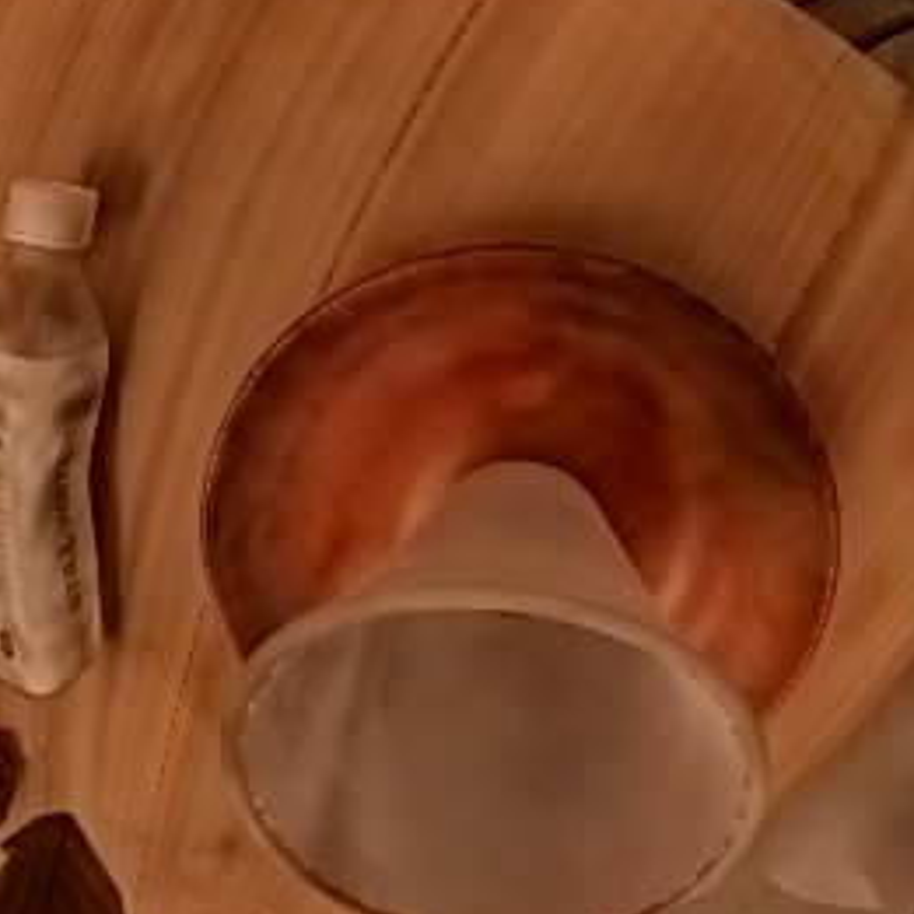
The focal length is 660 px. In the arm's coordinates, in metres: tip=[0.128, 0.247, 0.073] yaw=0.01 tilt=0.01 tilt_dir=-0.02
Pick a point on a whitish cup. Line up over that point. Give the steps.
Whitish cup: at (446, 817)
Where the gripper would land: (526, 541)
Gap right in the image ≈ -0.019 m
Gap up in the image ≈ -0.041 m
Image right, in the arm's axes = (cos(yaw), sin(yaw)) = (cos(0.01), sin(0.01)) = (1.000, 0.010)
Image up, in the arm's axes = (-sin(yaw), cos(yaw)) = (-0.010, 1.000)
Move = gap right × image right + gap up × image up = -0.019 × (1.000, 0.010) + (-0.041) × (-0.010, 1.000) = (-0.019, -0.041) m
Goal = tip + move = (0.128, 0.247) + (-0.019, -0.041) = (0.109, 0.206) m
Distance to move = √((-0.019)² + (-0.041)²) = 0.045 m
Lined up already (within 0.02 m)? 0.045 ≥ 0.02, so no
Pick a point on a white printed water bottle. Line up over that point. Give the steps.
White printed water bottle: at (40, 649)
Where the gripper would land: (526, 541)
Gap right in the image ≈ -0.201 m
Gap up in the image ≈ -0.042 m
Image right, in the arm's axes = (cos(yaw), sin(yaw)) = (cos(0.01), sin(0.01)) = (1.000, 0.010)
Image up, in the arm's axes = (-sin(yaw), cos(yaw)) = (-0.010, 1.000)
Move = gap right × image right + gap up × image up = -0.201 × (1.000, 0.010) + (-0.042) × (-0.010, 1.000) = (-0.201, -0.044) m
Goal = tip + move = (0.128, 0.247) + (-0.201, -0.044) = (-0.073, 0.203) m
Distance to move = √((-0.201)² + (-0.044)²) = 0.206 m
Lined up already (within 0.02 m)? 0.206 ≥ 0.02, so no
